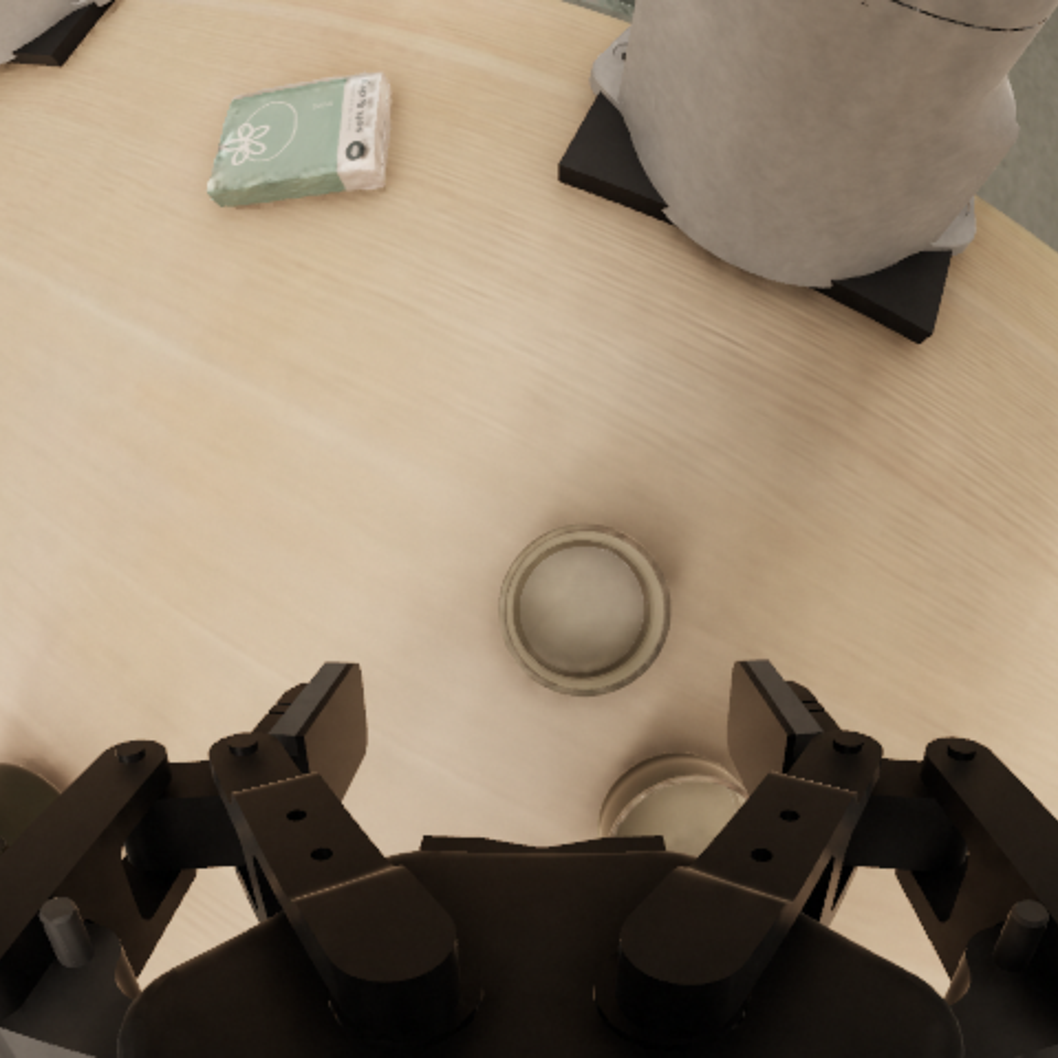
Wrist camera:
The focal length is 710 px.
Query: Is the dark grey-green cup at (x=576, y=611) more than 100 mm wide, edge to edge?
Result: Nope
